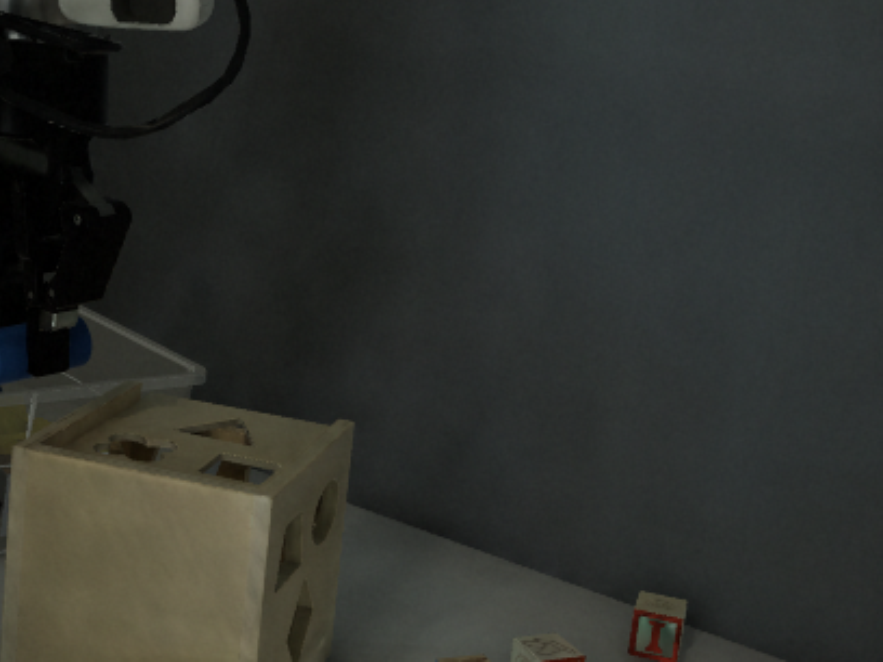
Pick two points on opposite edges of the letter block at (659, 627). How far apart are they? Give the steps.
Actual size ≈ 3.1 cm
Edge pixels: (632, 622), (683, 632)
Apparent size = √((683 - 632)² + (632 - 622)²) = 52 px
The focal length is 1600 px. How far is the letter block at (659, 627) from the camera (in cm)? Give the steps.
Distance from the camera = focal length × actual size / apparent size = 1600 × 3.1 / 52 = 95.4 cm
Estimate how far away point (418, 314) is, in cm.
112.4
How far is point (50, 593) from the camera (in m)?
0.818
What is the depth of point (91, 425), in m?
0.878
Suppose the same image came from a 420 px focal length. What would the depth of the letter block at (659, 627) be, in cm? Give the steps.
Distance from the camera = focal length × actual size / apparent size = 420 × 3.1 / 52 = 25.0 cm
